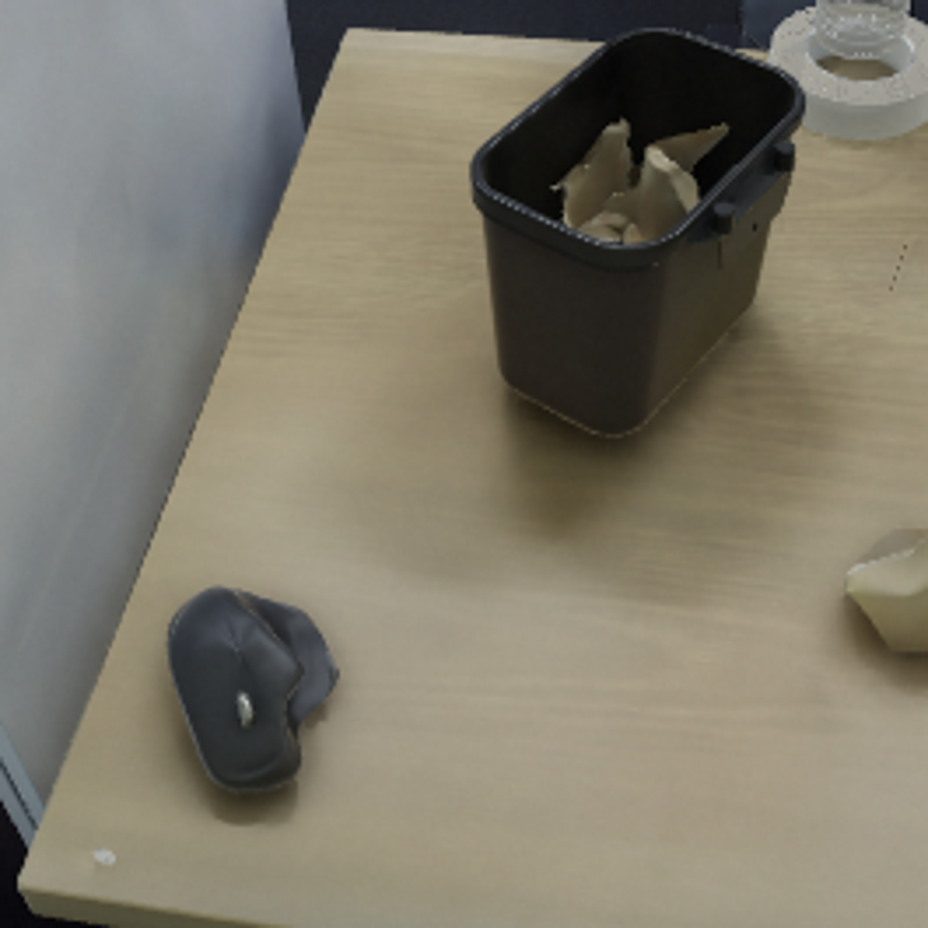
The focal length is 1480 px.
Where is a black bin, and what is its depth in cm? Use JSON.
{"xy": [621, 344], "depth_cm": 80.3}
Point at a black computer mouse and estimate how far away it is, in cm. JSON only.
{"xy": [246, 719], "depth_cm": 71.6}
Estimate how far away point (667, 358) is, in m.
0.841
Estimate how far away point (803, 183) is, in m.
1.030
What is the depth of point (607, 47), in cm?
86.4
